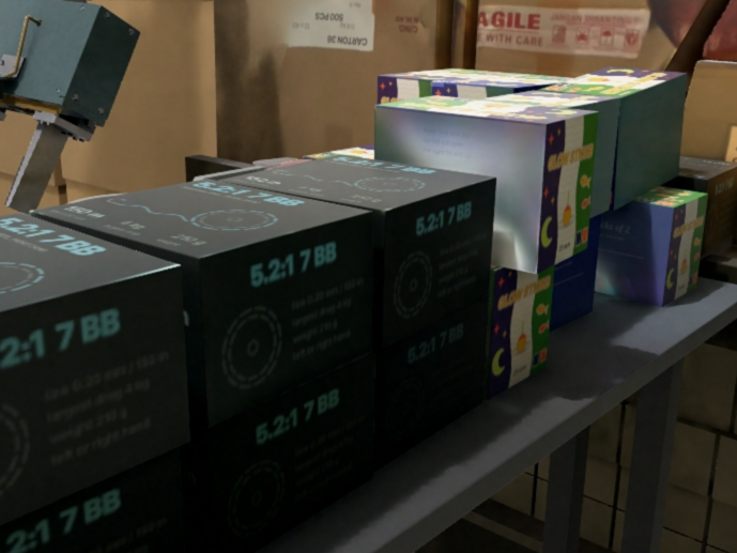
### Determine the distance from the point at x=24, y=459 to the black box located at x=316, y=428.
Roughly 159 millimetres

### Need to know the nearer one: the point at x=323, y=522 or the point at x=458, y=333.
The point at x=323, y=522

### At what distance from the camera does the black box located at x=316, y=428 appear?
Roughly 440 millimetres

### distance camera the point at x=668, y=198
Roughly 774 millimetres

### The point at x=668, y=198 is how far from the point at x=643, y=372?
Roughly 197 millimetres

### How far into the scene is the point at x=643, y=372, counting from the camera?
Roughly 648 millimetres

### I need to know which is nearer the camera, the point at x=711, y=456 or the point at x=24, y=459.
The point at x=24, y=459

